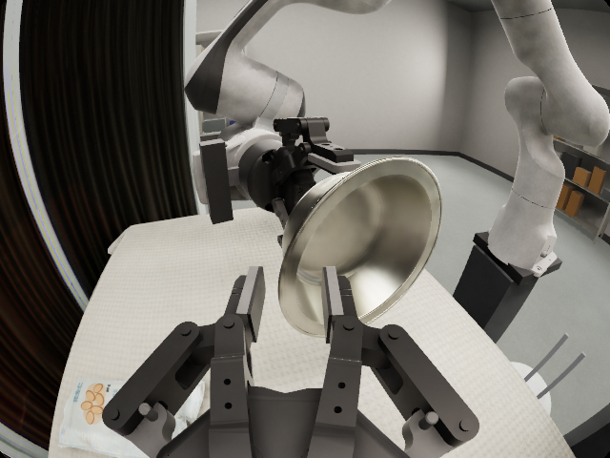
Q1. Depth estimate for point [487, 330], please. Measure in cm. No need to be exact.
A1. Around 49cm.

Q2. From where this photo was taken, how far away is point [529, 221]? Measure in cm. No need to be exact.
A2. It's 38cm away.

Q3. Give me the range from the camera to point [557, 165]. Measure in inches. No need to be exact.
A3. 12in, roughly.

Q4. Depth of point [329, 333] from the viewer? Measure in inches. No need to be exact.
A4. I'd say 5in.

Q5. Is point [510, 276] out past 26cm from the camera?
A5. yes

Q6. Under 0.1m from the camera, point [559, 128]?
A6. no

